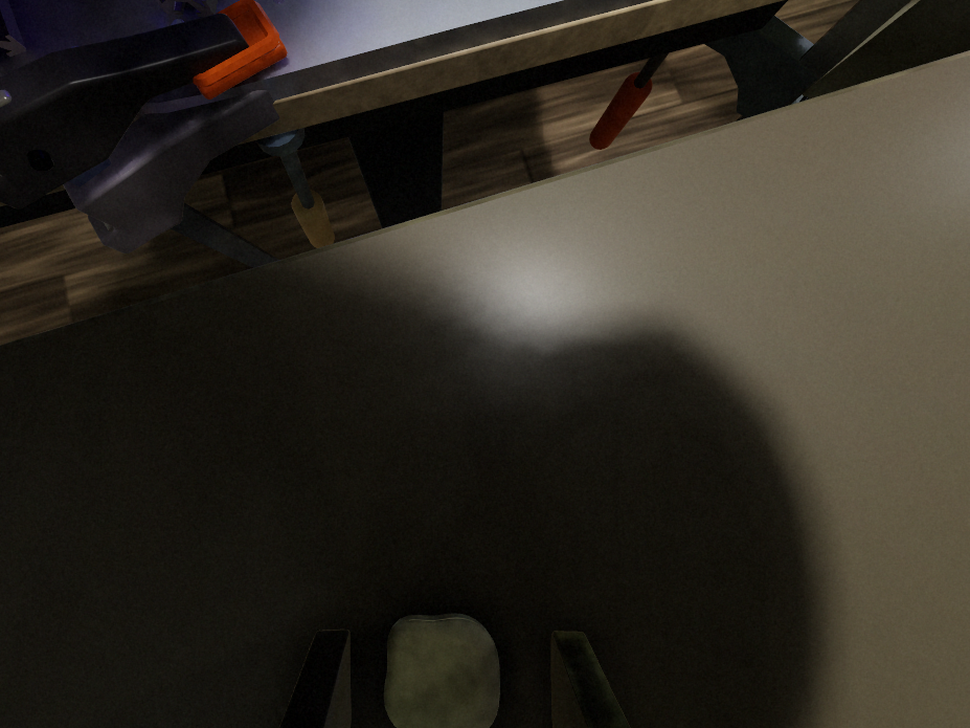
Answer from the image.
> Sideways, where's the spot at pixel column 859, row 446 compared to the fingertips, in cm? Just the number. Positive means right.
10.3
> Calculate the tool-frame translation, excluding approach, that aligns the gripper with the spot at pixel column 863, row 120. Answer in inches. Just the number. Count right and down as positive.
(4.6, -5.3)
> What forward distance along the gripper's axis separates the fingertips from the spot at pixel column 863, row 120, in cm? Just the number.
1.9
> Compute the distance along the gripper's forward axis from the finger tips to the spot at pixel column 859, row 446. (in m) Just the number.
0.010
